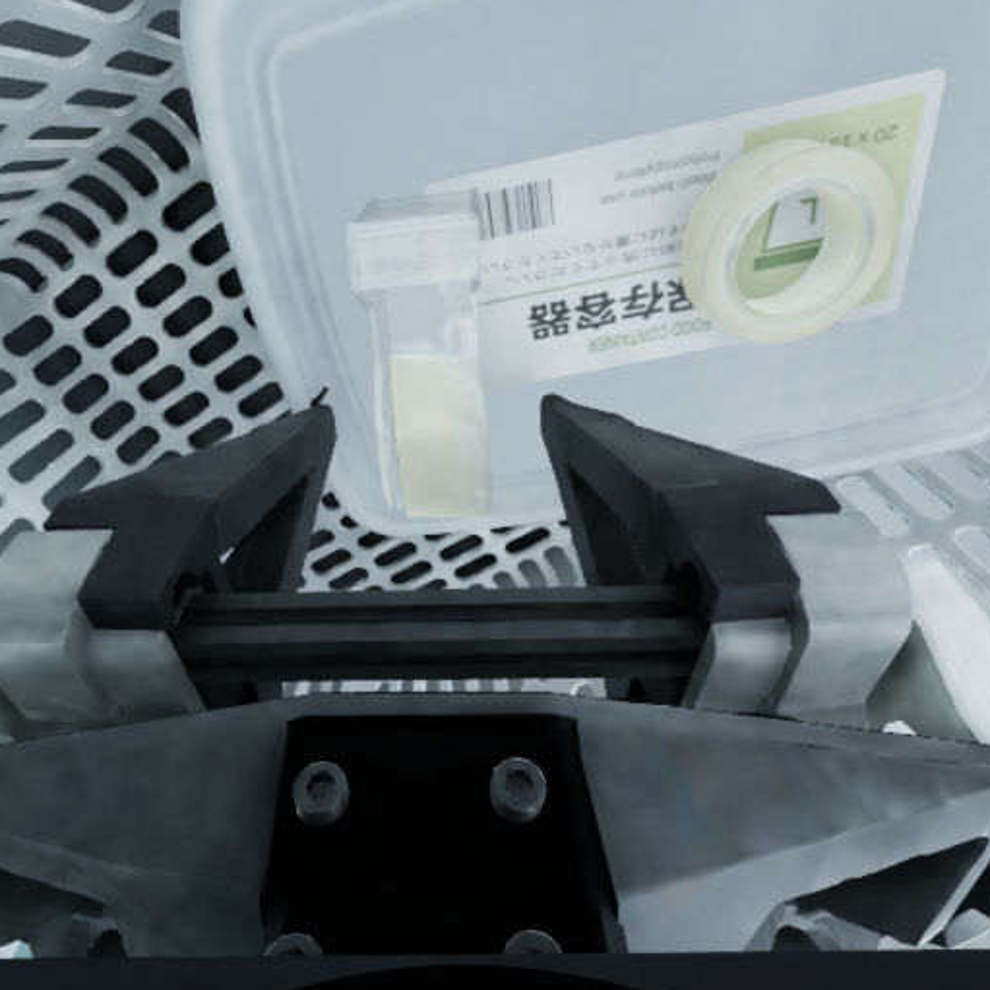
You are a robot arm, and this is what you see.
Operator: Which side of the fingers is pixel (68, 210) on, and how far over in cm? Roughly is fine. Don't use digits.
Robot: left by thirteen centimetres
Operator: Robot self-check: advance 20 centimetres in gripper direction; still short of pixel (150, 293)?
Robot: no
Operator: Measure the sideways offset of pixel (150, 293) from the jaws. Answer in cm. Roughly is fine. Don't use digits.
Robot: left by eleven centimetres
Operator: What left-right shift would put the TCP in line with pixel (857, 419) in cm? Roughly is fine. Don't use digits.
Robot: right by twelve centimetres
